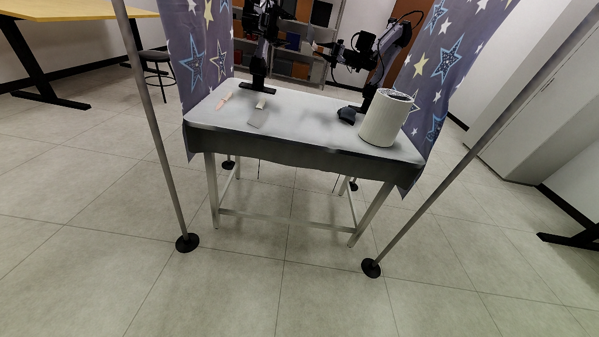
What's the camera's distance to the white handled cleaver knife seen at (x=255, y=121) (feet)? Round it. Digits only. 3
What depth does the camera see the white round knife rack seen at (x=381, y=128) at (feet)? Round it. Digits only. 3
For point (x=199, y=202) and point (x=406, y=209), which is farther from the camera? point (x=406, y=209)
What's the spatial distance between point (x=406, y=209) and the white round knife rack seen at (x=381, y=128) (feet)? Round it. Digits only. 4
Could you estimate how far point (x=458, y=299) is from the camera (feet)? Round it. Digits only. 4
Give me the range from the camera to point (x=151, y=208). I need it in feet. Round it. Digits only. 4
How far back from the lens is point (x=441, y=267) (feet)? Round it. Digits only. 4
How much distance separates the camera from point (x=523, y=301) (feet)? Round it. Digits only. 4
